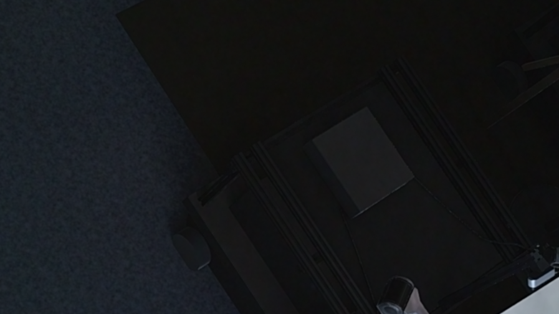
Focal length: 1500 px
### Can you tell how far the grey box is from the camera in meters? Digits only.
4.44

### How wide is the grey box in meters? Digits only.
0.24

